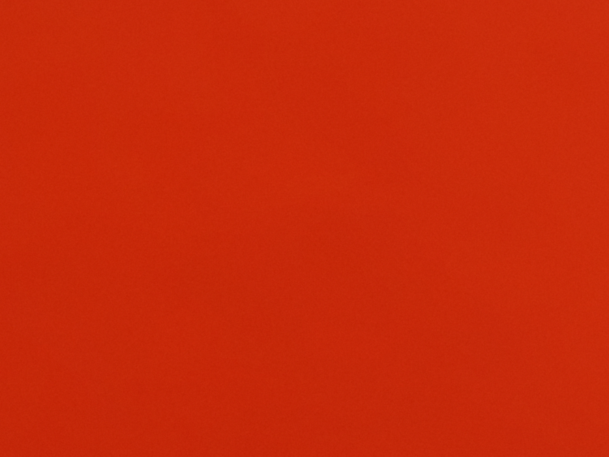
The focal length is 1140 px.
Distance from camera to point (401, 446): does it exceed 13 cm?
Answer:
Nope
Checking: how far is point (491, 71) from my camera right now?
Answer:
The range from the camera to point (491, 71) is 8.1 cm.
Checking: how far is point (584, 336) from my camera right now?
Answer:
The photo places point (584, 336) at a depth of 6.7 cm.
